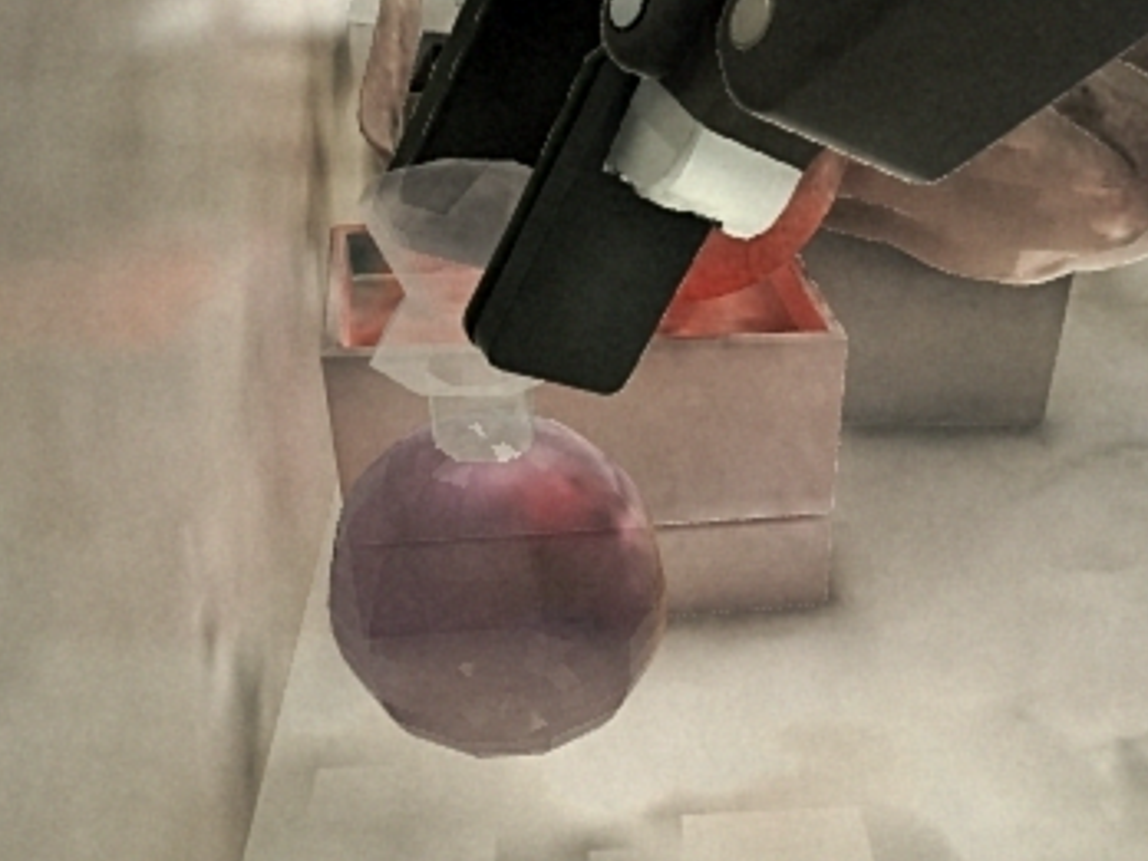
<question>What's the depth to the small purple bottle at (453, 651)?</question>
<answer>18.2 cm</answer>
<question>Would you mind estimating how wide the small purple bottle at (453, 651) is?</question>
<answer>4.5 cm</answer>
